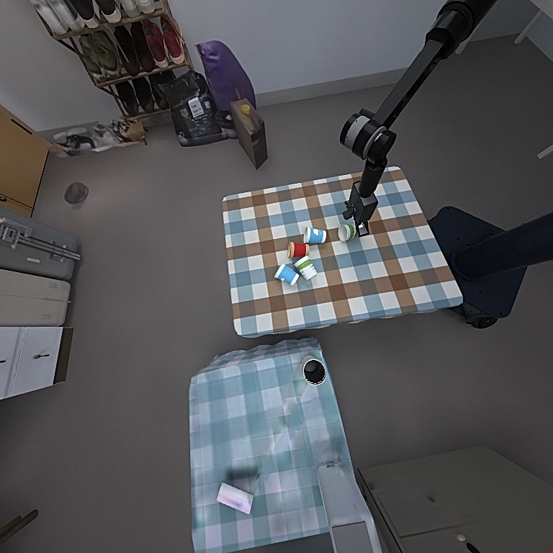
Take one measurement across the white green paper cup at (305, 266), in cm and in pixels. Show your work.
Physical size ≈ 8.4 cm
Edges: (300, 259), (312, 277)
Apparent size = sqrt((312 - 300)^2 + (277 - 259)^2) = 22 px
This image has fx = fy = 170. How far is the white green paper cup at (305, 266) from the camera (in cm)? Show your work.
Depth = focal length * physical size / apparent size = 170 * 8.4 / 22 = 64.9 cm
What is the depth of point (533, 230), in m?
0.598
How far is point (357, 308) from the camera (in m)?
0.675
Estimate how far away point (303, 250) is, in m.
0.694
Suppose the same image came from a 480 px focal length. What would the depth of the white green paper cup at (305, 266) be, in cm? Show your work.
Depth = focal length * physical size / apparent size = 480 * 8.4 / 22 = 183.3 cm
